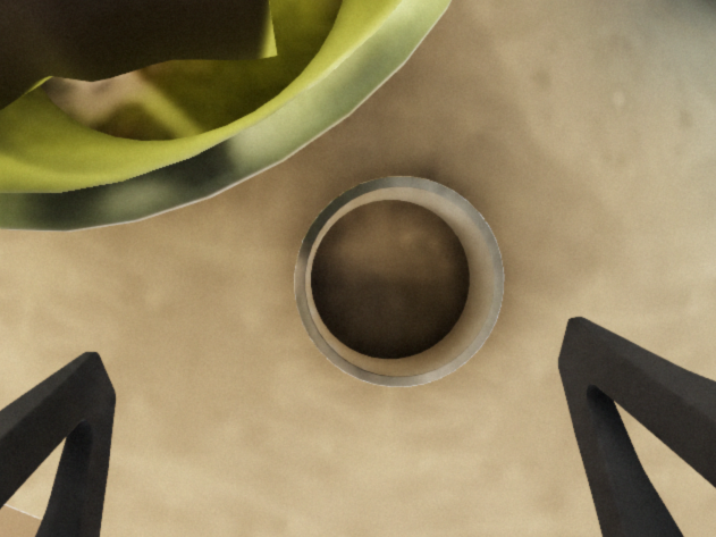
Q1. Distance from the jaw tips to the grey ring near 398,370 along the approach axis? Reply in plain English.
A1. 0.026m ahead.

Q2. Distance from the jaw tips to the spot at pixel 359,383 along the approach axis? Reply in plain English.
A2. 0.039m ahead.

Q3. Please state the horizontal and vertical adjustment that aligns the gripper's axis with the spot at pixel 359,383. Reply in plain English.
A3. 0.009m to the right and 0.047m down in the gripper's frame.

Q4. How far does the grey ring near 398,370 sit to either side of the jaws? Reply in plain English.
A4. Best guess: 0.019m to the right.

